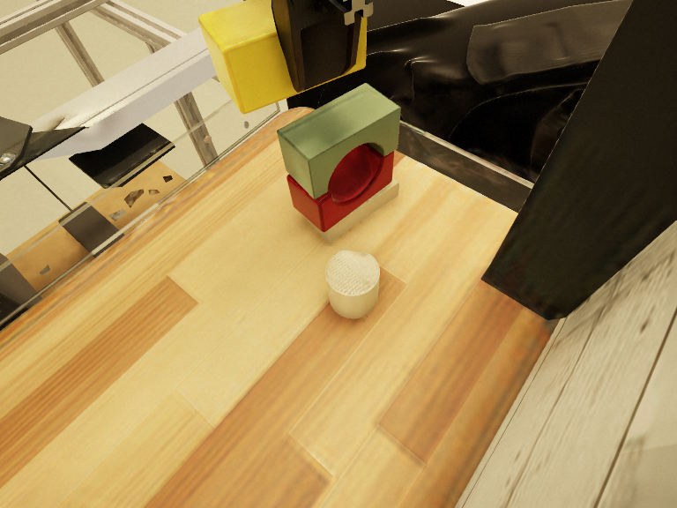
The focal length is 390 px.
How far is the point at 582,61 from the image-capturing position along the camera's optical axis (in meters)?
0.350

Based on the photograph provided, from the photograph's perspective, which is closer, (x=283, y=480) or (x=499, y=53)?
(x=283, y=480)

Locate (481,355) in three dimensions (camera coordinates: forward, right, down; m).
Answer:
(0.207, 0.076, 0.054)

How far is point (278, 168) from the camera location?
11.30 inches

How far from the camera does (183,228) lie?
10.31 inches

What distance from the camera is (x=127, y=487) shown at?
0.183 meters

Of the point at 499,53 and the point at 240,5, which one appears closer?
the point at 240,5

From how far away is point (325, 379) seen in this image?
205mm

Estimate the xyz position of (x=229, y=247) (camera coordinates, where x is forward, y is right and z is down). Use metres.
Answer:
(0.252, -0.070, -0.004)

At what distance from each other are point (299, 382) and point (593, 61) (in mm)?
373

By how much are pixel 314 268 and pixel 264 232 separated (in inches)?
1.72

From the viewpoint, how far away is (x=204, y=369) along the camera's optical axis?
0.691 ft

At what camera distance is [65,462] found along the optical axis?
0.190m

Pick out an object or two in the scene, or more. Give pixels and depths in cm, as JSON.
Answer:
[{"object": "plain block", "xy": [391, 190], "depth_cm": 25.6}, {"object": "red block", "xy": [360, 163], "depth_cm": 24.2}, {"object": "cylinder", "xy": [353, 294], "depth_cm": 19.7}, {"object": "green arch block", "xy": [338, 130], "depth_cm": 19.8}, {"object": "yellow block", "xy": [246, 58], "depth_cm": 14.5}]

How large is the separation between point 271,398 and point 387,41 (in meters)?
0.369

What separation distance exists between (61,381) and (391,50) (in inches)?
15.35

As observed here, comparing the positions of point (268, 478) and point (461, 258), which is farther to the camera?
point (461, 258)

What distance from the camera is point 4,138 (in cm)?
27.8
